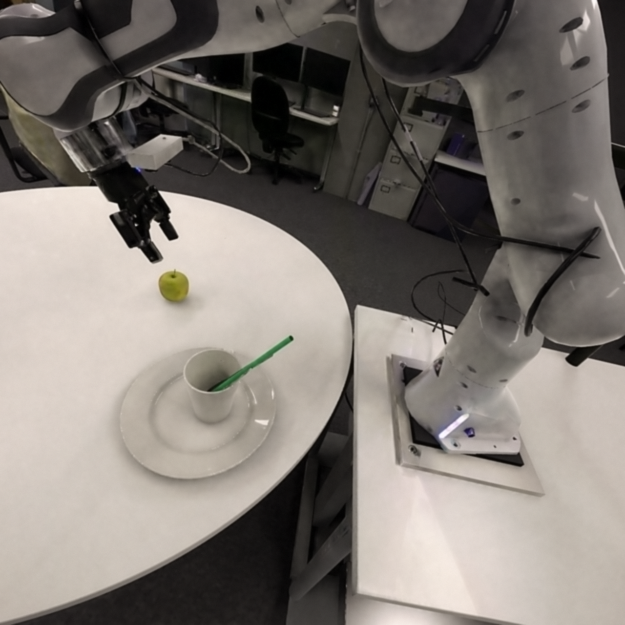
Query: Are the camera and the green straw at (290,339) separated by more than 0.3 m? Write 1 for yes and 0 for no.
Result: 1
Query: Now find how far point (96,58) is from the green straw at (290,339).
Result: 0.359 m
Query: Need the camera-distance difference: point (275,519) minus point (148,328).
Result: 0.410 m
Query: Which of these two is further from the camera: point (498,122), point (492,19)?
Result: point (498,122)
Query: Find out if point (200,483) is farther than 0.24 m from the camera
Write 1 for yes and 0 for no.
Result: 1
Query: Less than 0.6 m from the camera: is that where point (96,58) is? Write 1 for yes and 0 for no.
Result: 1
